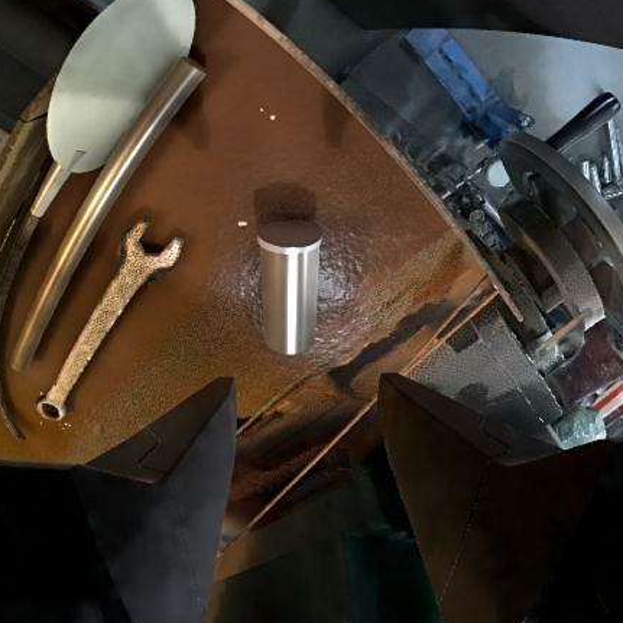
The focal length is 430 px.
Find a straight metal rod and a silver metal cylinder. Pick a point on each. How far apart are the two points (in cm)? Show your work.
Straight metal rod: at (159, 113), depth: about 10.7 cm
Silver metal cylinder: at (292, 249), depth: about 13.0 cm
Offset in the image plane: about 5.4 cm
Depth offset = 13.0 - 10.7 = 2.3 cm
Distance = sqrt(offset in the image plane^2 + depth offset^2) = sqrt(5.4^2 + 2.3^2) = 5.9 cm
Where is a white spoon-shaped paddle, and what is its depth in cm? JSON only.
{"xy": [155, 41], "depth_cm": 8.7}
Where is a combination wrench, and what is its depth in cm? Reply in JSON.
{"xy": [120, 291], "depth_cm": 15.4}
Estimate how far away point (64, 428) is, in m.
0.219
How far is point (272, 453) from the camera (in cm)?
25.5
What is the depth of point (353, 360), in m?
0.199
